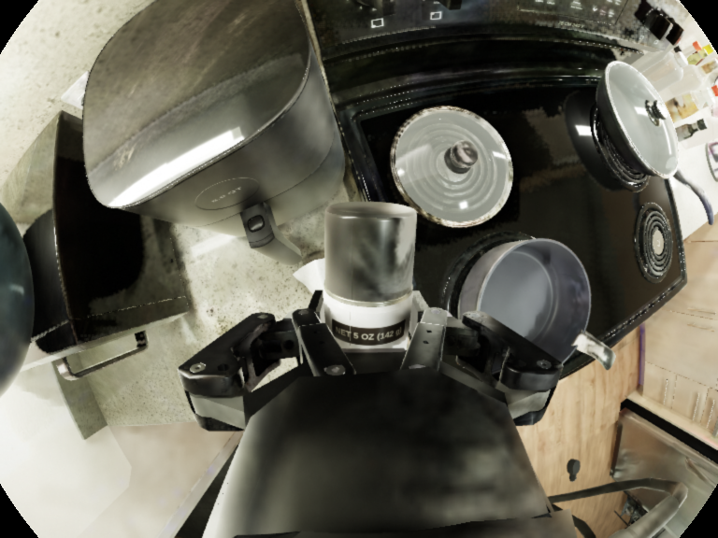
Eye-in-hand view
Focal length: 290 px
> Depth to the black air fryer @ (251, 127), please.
18.1 cm
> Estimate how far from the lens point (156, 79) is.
17.5 cm
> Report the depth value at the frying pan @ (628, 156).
34.7 cm
